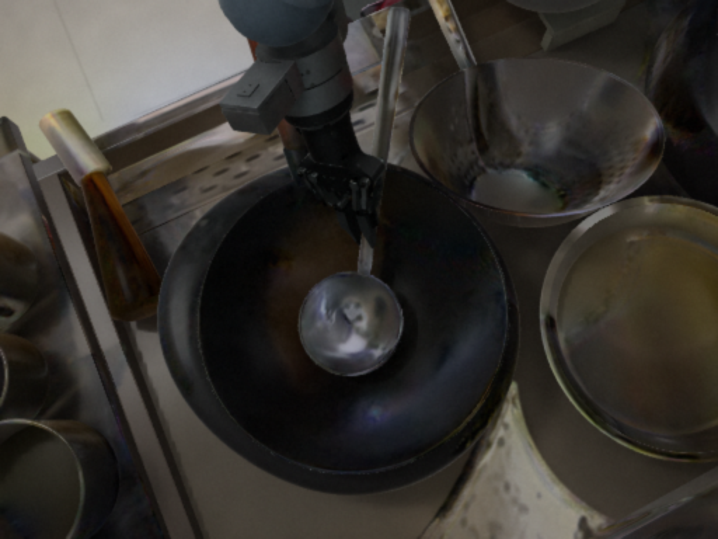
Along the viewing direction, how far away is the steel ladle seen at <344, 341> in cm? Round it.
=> 70
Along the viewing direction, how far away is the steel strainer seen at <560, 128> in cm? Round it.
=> 81
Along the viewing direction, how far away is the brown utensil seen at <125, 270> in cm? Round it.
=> 72
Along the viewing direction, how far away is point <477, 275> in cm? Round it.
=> 66
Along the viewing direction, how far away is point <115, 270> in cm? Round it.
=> 72
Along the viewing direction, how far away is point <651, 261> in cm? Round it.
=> 76
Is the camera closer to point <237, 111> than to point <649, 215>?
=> Yes.
